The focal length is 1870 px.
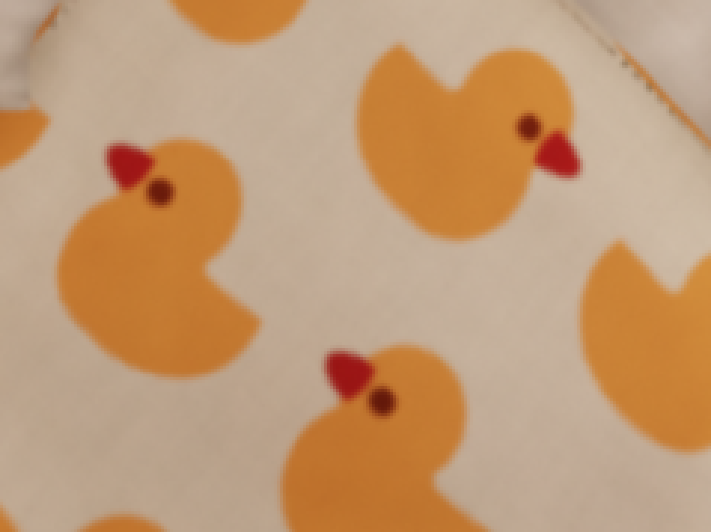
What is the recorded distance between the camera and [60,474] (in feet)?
0.426

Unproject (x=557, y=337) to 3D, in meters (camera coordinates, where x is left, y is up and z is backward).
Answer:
(-0.014, -0.005, -0.134)

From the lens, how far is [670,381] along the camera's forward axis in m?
0.135

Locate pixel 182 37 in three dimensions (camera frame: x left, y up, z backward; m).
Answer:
(0.013, 0.017, -0.135)

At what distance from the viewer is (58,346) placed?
0.131 metres

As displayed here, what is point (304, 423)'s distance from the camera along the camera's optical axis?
0.131 meters

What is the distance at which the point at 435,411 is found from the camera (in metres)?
0.131

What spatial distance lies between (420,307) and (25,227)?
0.029m

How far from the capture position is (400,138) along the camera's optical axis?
0.442 feet

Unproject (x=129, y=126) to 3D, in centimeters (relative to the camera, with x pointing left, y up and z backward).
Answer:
(1.6, 1.0, -13.5)

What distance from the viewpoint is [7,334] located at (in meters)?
0.132

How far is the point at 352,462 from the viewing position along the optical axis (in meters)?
0.129

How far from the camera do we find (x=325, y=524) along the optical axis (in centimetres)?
12.9
